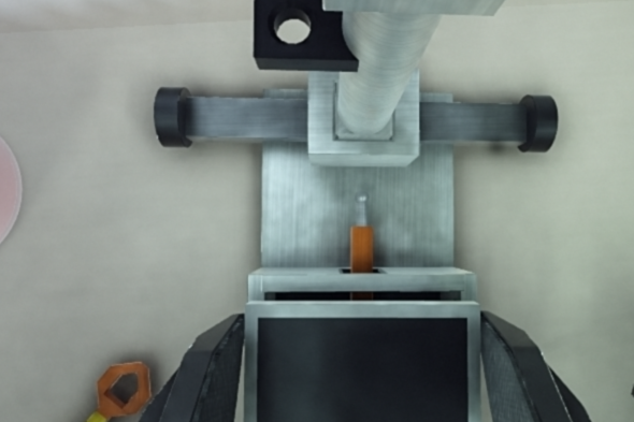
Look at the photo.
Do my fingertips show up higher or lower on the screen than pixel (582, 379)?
Higher.
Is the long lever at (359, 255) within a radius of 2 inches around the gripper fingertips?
Yes.
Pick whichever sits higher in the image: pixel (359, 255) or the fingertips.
Pixel (359, 255).
